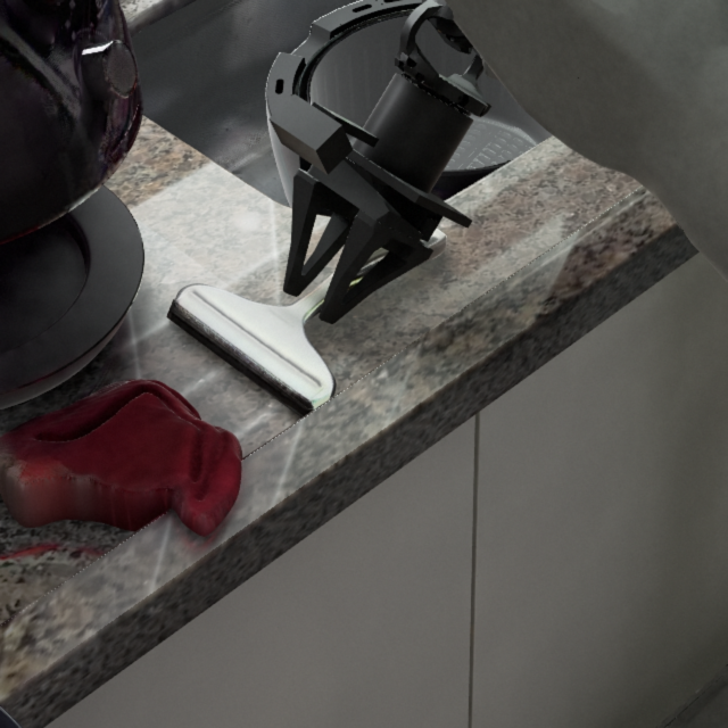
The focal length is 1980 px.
How far away does the spot at pixel (556, 2) sit from the point where this was shot (centimetres)? No need to be exact. Number only.
=> 94
Of the spot at pixel (683, 160) and the spot at pixel (381, 166), which one is farther from the camera?
=> spot at pixel (381, 166)
Tell me: the white squeegee at (294, 365) or the spot at pixel (717, 448), which is nearer the camera?
=> white squeegee at (294, 365)
Does the red cloth at (94, 446) fall at a range of less than 47 centimeters from the camera? Yes or no?
=> no
i need the depth for the spot at pixel (34, 522)
Report lengths in centimetres. No need to be exact. Number only.
=> 114
how far away is the spot at pixel (309, 151) from the camera in this shot
Report lengths in centimetres. No need to be exact. Number only.
=> 116
The spot at pixel (155, 474) — depth (centimetres)? No need to be exact. Number only.
=> 113
Next, the distance between the red cloth at (94, 446) and the white squeegee at (294, 365). Report lengths in centimetres. No need to be exact. Number only.
=> 14
